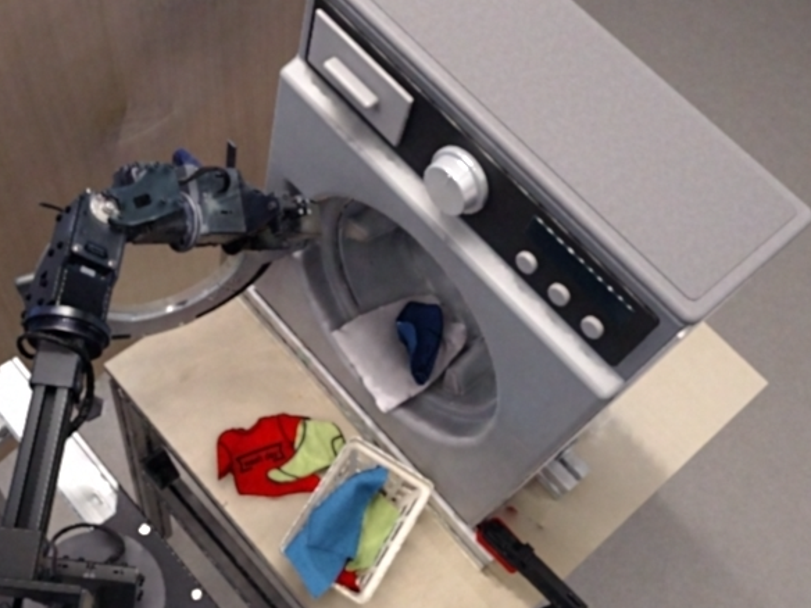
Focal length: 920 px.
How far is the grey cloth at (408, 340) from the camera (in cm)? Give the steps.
Physical size ≈ 11.6 cm
Edge pixels: (358, 373), (449, 314)
Size in pixels = √((449 − 358)² + (373 − 314)²) = 108 px
Distance = focal length × physical size / size in pixels = 920 × 11.6 / 108 = 98.8 cm
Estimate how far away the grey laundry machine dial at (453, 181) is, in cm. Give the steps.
Physical size ≈ 5.0 cm
Edge pixels: (431, 159), (480, 208)
Size in pixels = √((480 − 431)² + (208 − 159)²) = 69 px
Distance = focal length × physical size / size in pixels = 920 × 5.0 / 69 = 66.7 cm
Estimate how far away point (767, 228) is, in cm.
59.2
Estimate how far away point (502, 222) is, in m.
0.643
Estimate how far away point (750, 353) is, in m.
2.006
